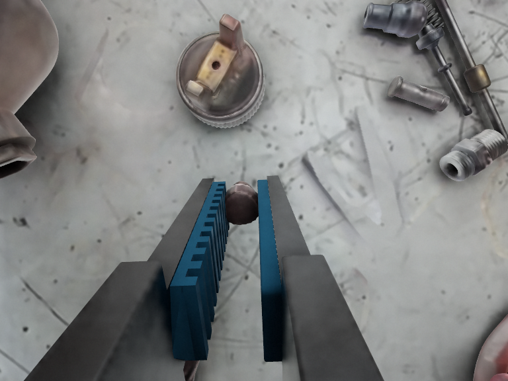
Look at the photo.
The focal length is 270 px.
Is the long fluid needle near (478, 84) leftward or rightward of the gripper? Right
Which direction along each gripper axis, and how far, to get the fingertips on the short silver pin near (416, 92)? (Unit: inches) 2.9 inches right, 1.2 inches up and 1.8 inches forward
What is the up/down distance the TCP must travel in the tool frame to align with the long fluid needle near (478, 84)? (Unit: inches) 1.4 inches up
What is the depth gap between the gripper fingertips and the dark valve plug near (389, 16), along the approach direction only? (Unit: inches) 2.1 inches
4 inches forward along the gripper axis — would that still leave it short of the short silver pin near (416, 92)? No
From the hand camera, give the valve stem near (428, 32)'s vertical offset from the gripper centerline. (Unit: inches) 2.2 inches up
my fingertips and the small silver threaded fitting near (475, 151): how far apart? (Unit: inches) 4.0 inches
